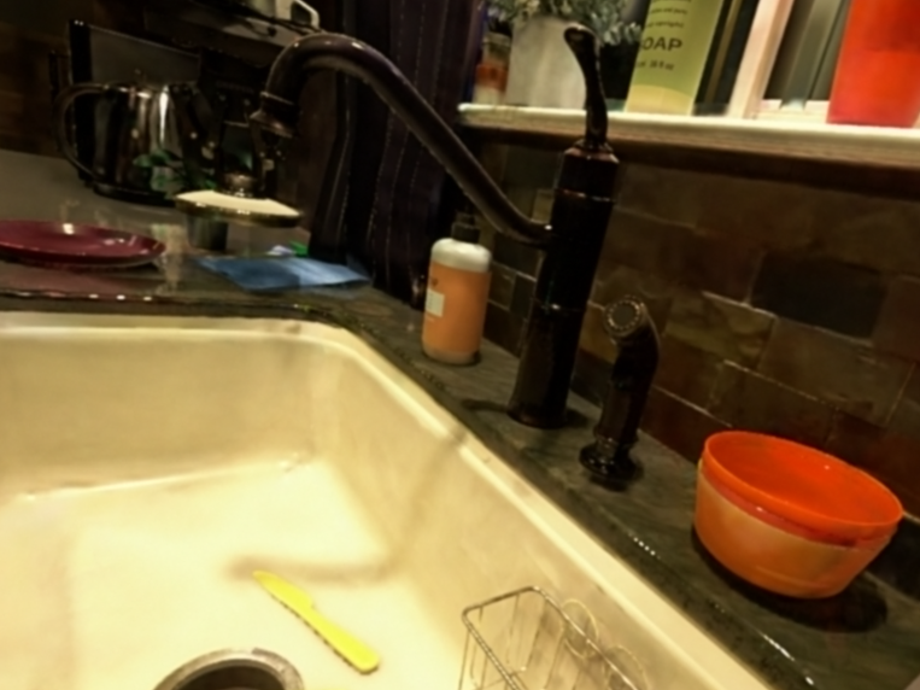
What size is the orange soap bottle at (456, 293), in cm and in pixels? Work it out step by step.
Real size ≈ 12.6 cm
Opposite edges: (447, 362), (464, 243)
Size in pixels = √((464 − 447)² + (362 − 243)²) = 120 px
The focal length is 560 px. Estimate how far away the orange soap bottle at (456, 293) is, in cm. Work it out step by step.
Depth = focal length × real size / size in pixels = 560 × 12.6 / 120 = 58.8 cm
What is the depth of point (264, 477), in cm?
71.4
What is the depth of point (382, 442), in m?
0.63
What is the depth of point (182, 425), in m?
0.67
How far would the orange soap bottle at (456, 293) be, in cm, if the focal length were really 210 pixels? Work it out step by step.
Depth = focal length × real size / size in pixels = 210 × 12.6 / 120 = 22.1 cm
